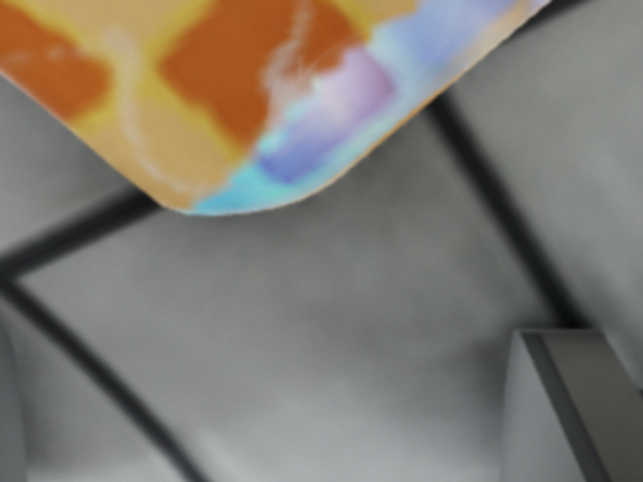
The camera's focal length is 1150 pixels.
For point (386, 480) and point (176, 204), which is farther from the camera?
Point (386, 480)

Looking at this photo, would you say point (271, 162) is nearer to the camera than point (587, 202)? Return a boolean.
True

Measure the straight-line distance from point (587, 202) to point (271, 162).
0.038m

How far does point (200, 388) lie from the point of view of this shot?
0.101m

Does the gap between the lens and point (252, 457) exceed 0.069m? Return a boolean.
True

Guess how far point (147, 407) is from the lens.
0.103m

